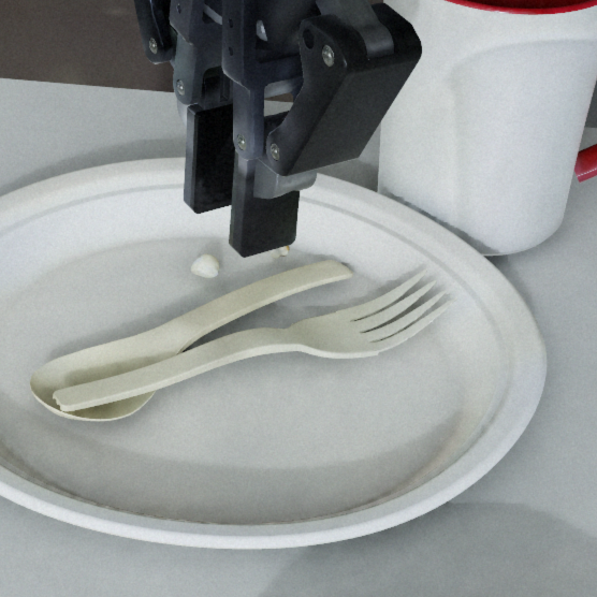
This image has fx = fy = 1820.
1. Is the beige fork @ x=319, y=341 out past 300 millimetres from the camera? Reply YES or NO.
YES
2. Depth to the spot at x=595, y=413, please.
623 millimetres
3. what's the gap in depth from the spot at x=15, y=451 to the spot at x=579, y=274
111 millimetres
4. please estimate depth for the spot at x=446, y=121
663 millimetres
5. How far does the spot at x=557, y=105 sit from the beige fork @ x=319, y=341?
125 millimetres
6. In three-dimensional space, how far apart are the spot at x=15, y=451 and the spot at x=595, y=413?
197 millimetres
